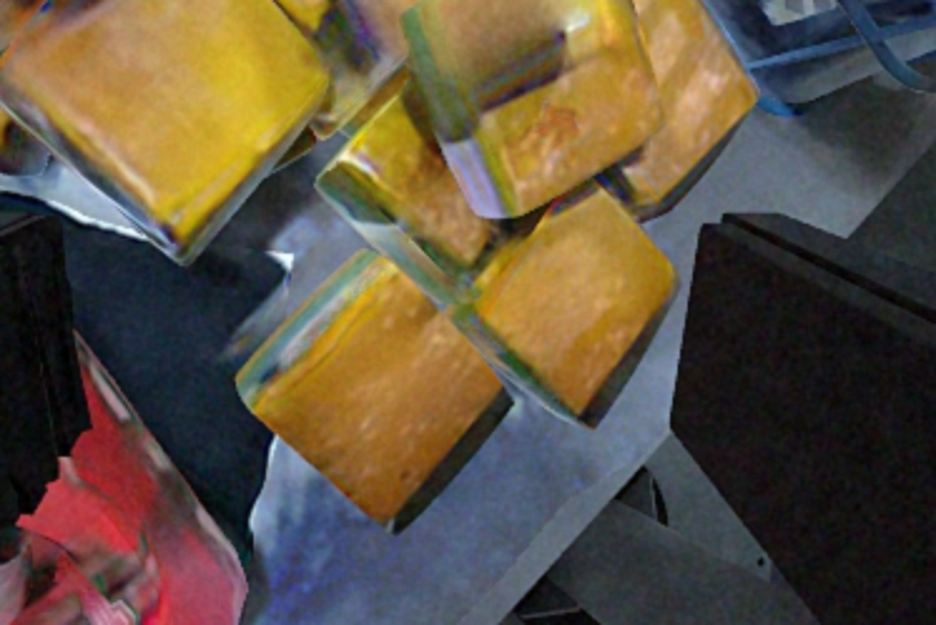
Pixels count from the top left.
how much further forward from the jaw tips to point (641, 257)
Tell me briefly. Around 7.2 inches to go.
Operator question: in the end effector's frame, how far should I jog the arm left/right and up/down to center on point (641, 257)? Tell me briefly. Shift 4.2 inches to the right and 1.9 inches down.
